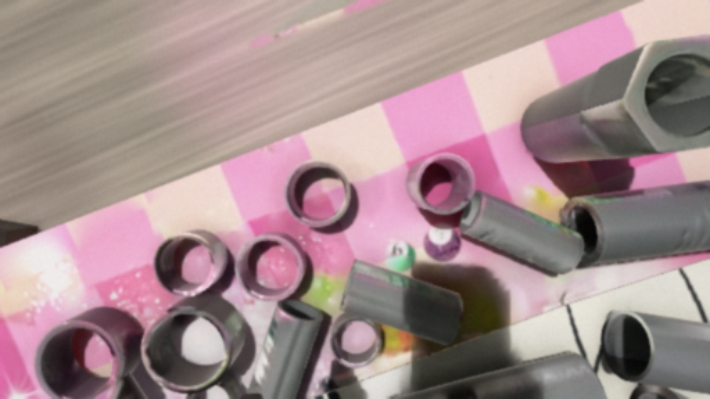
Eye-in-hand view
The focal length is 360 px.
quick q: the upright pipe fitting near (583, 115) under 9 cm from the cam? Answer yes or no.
no

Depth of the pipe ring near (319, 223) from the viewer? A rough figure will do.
14 cm

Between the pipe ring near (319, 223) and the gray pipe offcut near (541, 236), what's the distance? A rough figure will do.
9 cm

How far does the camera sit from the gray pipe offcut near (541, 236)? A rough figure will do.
14 cm

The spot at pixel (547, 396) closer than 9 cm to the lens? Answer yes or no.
no

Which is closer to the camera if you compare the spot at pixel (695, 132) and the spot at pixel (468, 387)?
the spot at pixel (695, 132)

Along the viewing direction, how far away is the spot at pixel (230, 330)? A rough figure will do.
14 cm

